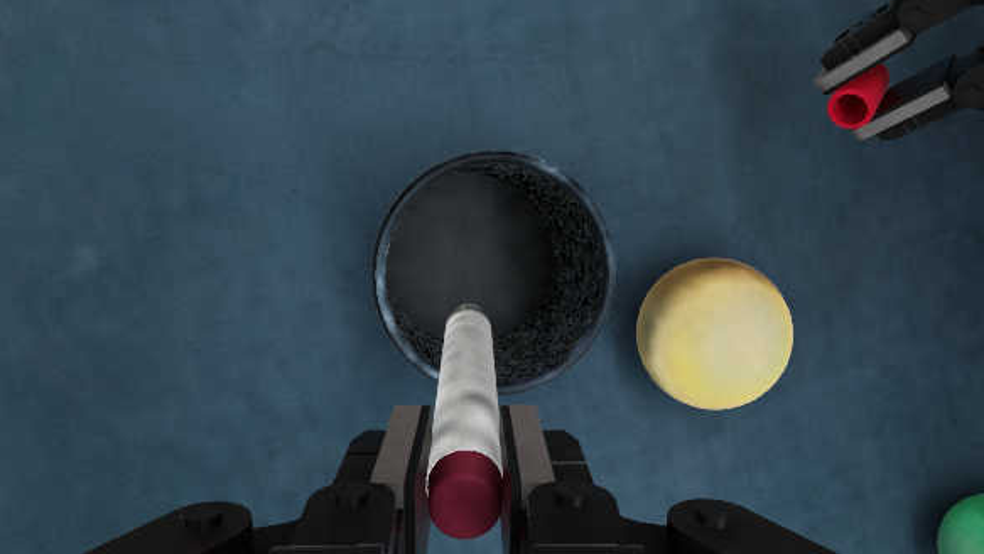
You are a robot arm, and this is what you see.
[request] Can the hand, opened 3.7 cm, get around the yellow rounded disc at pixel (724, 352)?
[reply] No
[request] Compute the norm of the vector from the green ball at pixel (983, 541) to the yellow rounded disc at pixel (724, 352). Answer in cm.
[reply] approx 17 cm
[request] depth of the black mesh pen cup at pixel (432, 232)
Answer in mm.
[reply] It's 365 mm away.
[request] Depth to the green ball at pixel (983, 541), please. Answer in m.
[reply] Approximately 0.38 m.
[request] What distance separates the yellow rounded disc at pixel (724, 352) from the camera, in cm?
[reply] Somewhere near 32 cm.
